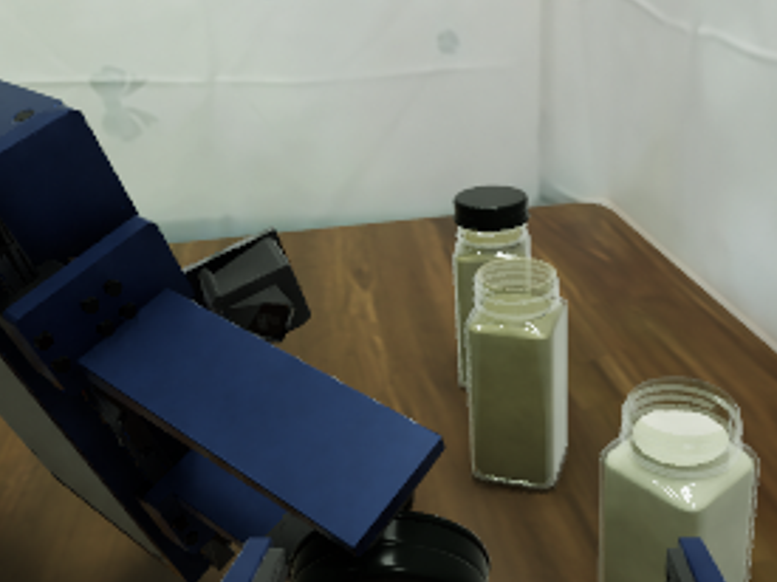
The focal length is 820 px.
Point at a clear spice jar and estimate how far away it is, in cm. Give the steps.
Pixel: (518, 309)
Edges: (517, 257), (517, 488)
Size in the image = 488 − 257 = 231 px
Real size ≈ 10.6 cm
Distance from the camera = focal length × real size ÷ size in the image = 820 × 10.6 ÷ 231 = 37.6 cm
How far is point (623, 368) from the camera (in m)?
0.47
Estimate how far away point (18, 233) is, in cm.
18.5
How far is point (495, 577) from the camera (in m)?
0.33
